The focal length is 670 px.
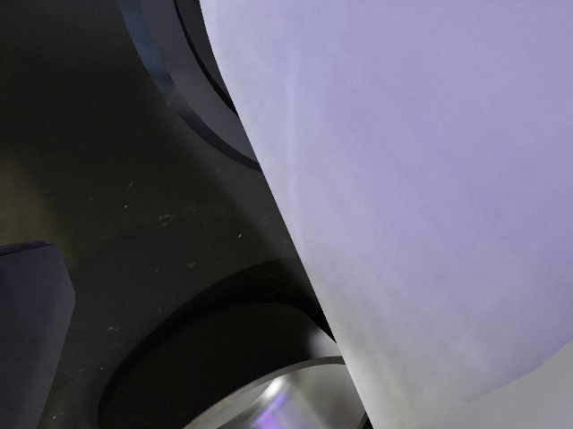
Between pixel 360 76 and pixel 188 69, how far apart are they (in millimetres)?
129

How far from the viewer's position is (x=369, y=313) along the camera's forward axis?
63mm

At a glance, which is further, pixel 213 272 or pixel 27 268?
pixel 213 272

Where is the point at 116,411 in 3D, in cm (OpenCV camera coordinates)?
(-5.9, 6.8, 23.3)

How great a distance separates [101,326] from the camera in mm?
226

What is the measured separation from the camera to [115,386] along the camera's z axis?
249mm

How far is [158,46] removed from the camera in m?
0.17

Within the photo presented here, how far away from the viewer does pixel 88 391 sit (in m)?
0.24

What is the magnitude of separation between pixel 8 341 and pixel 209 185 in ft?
0.47

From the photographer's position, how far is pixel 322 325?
305 millimetres

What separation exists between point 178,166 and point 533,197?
0.17m

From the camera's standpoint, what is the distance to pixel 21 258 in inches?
2.96

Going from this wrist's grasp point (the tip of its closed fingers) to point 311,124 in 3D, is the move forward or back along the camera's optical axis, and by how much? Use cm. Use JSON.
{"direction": "back", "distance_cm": 2.3}

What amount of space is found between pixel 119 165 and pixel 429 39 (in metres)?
0.15

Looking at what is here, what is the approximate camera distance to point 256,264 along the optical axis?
0.823 feet

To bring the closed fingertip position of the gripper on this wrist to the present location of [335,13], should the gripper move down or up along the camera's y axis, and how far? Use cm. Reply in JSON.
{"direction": "up", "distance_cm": 2.4}

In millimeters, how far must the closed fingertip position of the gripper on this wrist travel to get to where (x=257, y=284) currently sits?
169

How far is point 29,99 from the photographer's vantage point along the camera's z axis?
0.16 meters

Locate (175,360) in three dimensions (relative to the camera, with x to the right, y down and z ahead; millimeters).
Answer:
(-38, 50, 229)

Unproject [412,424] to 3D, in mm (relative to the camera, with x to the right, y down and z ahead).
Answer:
(11, 18, 59)

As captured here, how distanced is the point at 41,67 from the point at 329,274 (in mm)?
112

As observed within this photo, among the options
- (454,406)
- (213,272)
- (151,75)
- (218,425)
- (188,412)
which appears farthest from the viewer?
(218,425)

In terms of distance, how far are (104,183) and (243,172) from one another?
1.85 inches

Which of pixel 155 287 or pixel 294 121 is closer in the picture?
pixel 294 121

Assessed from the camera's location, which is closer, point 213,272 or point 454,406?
point 454,406

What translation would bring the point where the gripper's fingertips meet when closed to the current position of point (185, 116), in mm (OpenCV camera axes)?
(-27, -35, 98)

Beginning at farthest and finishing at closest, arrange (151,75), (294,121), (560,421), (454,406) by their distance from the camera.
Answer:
(151,75)
(294,121)
(454,406)
(560,421)
